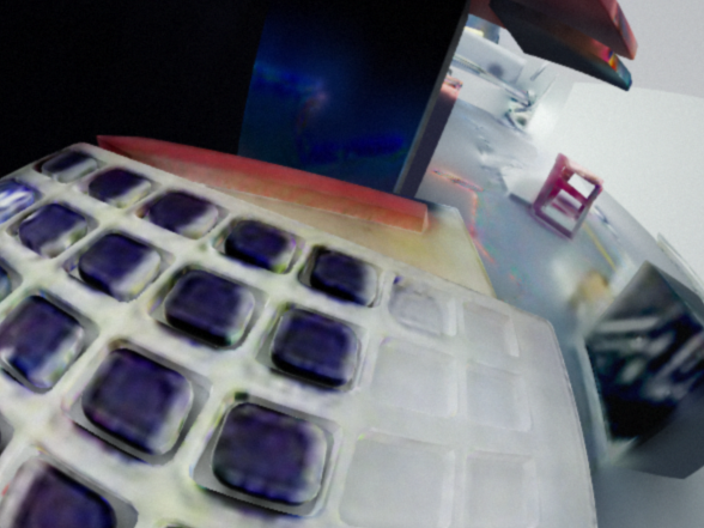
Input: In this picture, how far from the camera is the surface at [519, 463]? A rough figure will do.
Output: about 6 inches
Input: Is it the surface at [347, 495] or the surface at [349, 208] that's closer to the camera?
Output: the surface at [347, 495]
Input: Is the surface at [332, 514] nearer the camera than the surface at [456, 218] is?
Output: yes
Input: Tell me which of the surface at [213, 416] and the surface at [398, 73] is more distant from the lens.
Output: the surface at [398, 73]
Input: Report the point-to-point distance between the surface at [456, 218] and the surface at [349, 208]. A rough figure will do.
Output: about 7 inches
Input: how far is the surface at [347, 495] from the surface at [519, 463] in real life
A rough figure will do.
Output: about 4 inches
